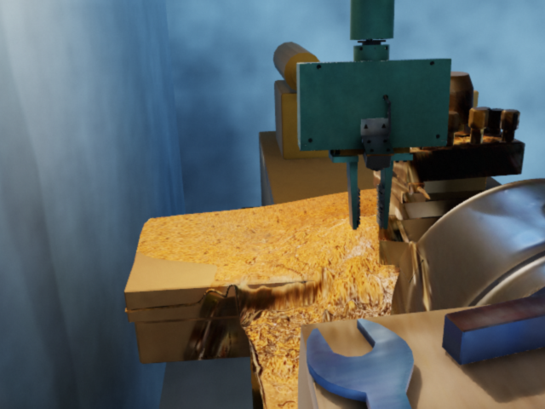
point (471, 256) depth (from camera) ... 16.9 in
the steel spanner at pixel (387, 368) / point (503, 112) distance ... 24.5 in
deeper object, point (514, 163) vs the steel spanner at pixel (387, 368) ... point (514, 163)
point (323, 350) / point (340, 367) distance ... 0.5 in
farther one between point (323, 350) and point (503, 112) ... point (503, 112)
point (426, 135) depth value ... 23.1 in
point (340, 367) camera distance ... 8.9 in
